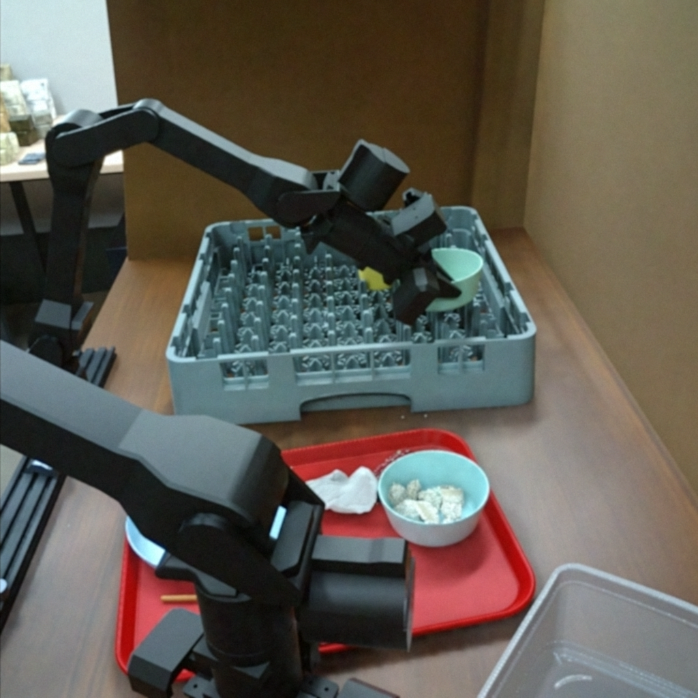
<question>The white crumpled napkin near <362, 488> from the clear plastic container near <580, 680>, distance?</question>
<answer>Looks like 29.6 centimeters.</answer>
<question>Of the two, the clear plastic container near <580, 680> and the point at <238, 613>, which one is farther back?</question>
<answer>The more distant is the clear plastic container near <580, 680>.</answer>
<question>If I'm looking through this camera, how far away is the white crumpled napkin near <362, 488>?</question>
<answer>It's 85.7 centimeters away.</answer>
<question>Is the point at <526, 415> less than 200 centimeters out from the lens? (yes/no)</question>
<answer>yes</answer>
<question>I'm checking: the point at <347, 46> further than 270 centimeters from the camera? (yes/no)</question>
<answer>no</answer>
